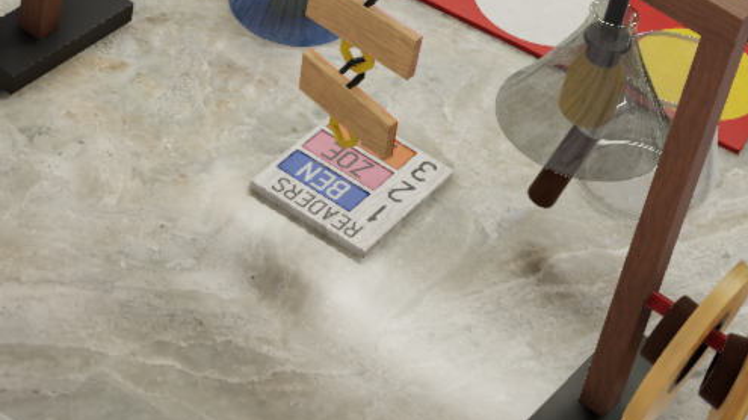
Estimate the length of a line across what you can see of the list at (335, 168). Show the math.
True size: about 9.8 cm
Endpoints: (295, 143), (410, 215)
Size in pixels = sqrt((410 - 295)^2 + (215 - 143)^2) = 136 px
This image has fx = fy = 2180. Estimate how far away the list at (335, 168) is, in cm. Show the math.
Distance = focal length * true size / size in pixels = 2180 * 9.8 / 136 = 157.1 cm
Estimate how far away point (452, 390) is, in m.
1.372
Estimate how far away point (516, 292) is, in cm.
145.2
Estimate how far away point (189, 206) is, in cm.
144.6
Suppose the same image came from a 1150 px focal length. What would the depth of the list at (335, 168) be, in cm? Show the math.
Distance = focal length * true size / size in pixels = 1150 * 9.8 / 136 = 82.9 cm
